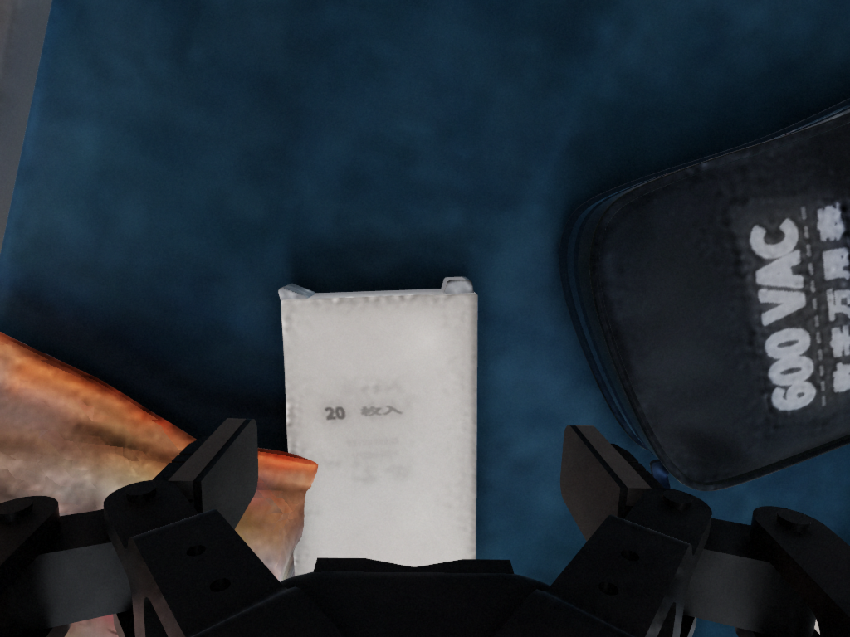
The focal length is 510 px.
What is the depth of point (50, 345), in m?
0.21
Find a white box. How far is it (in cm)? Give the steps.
Location: (368, 493)
Opposite edges: (286, 430), (477, 419)
Span in pixels = sqrt((477 - 286)^2 + (430 - 419)^2) = 191 px
Physical span ≈ 7.6 cm
Distance from the camera = focal length * physical span / span in pixels = 510 * 7.6 / 191 = 20.3 cm
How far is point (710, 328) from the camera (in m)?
0.18
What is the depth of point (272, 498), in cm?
19.6
